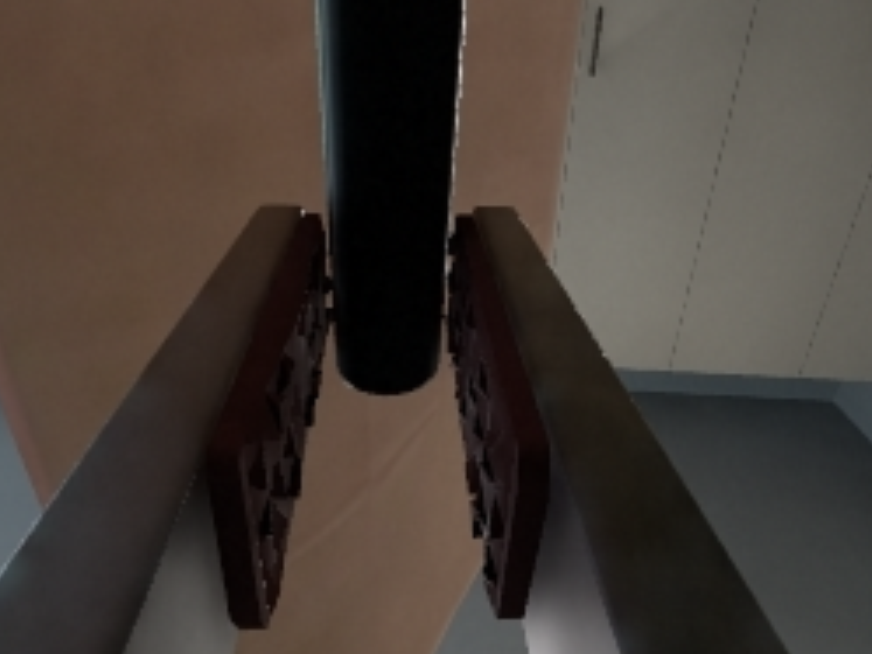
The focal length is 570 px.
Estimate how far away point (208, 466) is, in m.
0.032
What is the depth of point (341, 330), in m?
0.069
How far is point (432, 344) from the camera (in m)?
0.070
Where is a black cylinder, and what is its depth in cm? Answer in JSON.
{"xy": [383, 113], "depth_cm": 5.5}
